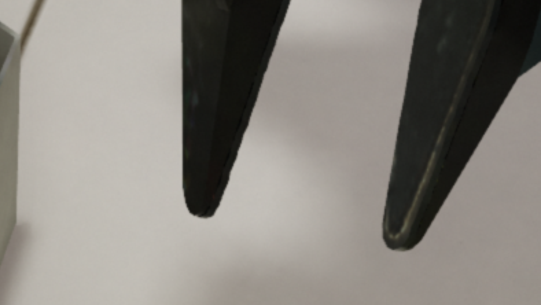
Depth of the spot at <430, 146> from the viewer?

roughly 25.0 centimeters

I need to know if the spot at <537, 55> is closer than 60 centimeters to the camera.

yes

Give me the depth of the spot at <497, 98>.

roughly 24.7 centimeters

